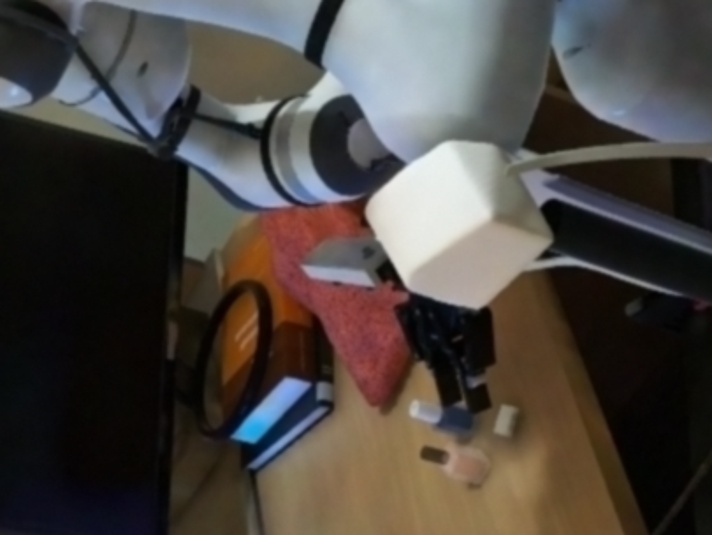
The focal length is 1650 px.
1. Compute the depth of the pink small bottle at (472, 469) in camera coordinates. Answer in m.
About 1.59m
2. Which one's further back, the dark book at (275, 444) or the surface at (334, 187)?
The dark book at (275, 444)
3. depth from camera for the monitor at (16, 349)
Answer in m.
About 1.88m
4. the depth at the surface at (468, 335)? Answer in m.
About 1.48m
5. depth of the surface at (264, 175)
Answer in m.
About 1.44m
